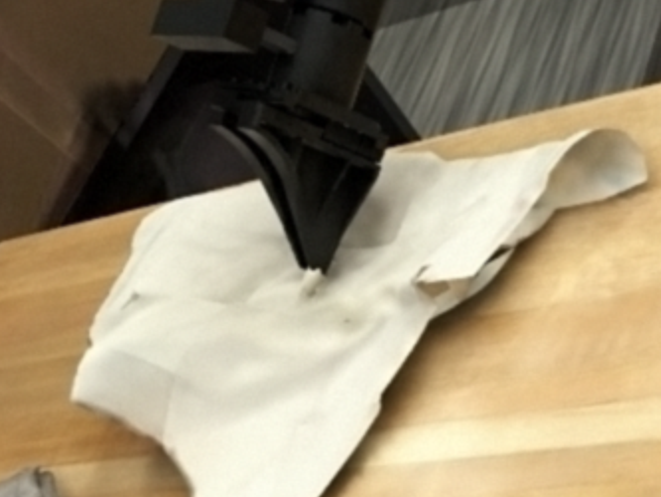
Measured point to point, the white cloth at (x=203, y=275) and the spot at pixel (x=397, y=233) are 13.5 cm apart.
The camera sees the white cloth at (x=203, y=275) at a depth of 99.1 cm.
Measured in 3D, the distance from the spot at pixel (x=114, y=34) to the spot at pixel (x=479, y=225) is 120.2 cm.
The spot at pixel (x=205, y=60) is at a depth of 237.2 cm.
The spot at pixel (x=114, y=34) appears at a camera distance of 198.2 cm.
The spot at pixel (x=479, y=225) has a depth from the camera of 87.4 cm.
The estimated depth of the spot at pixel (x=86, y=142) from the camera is 192.1 cm.
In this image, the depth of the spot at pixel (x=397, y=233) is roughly 96.2 cm.
